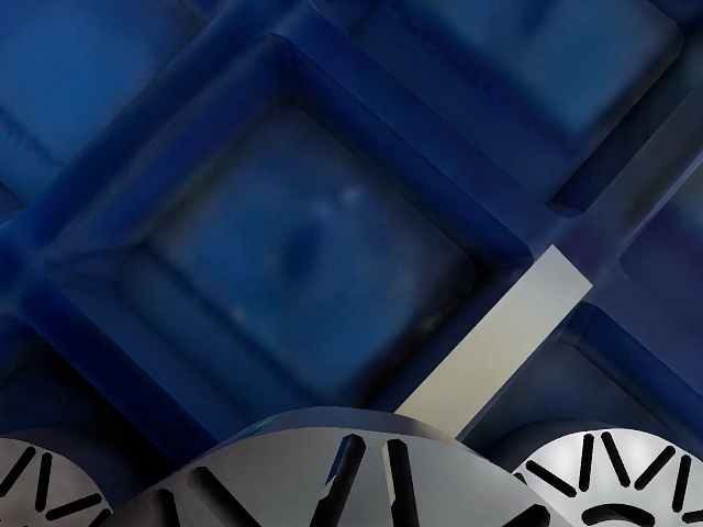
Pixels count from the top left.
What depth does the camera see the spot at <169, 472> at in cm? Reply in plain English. Maybe 22.1 cm.
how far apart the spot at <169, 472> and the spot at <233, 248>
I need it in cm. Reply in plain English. 7.5 cm or so.
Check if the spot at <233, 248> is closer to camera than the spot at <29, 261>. No
